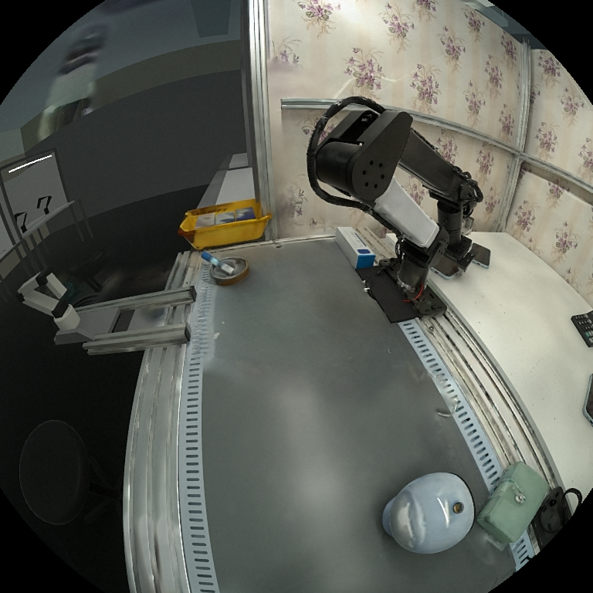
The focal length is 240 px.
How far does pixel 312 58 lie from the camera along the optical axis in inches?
15.78

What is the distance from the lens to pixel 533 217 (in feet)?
2.12

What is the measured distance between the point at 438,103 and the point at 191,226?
901 mm

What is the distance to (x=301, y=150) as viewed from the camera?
1.863 feet

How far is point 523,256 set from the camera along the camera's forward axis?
0.63 m

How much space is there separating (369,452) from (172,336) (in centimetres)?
36.1

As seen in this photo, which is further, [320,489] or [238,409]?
[238,409]

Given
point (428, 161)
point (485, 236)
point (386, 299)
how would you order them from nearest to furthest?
point (428, 161)
point (386, 299)
point (485, 236)

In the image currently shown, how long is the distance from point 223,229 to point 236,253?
0.259 feet

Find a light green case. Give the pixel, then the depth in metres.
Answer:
(509,469), 0.177 metres

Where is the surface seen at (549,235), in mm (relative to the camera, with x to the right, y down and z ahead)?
(1032, -247, 581)

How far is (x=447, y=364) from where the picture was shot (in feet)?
1.13

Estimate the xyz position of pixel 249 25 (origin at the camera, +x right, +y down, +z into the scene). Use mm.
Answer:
(-113, -647, 307)

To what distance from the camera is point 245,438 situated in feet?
0.90

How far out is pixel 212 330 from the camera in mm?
423

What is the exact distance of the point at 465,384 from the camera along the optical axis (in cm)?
31.5

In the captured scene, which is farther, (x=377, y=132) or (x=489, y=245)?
(x=489, y=245)

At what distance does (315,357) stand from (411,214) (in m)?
0.27
